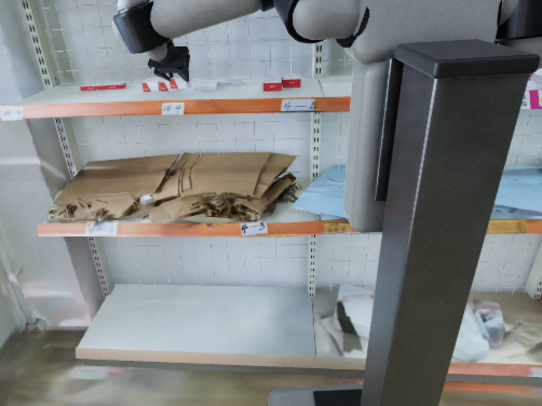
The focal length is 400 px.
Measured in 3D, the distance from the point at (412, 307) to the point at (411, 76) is 323 mm.
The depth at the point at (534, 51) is 560 mm.
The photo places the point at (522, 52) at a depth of 442 mm.
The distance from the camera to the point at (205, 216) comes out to 1198 mm.
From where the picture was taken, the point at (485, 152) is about 482 mm away.
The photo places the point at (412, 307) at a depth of 597 mm.
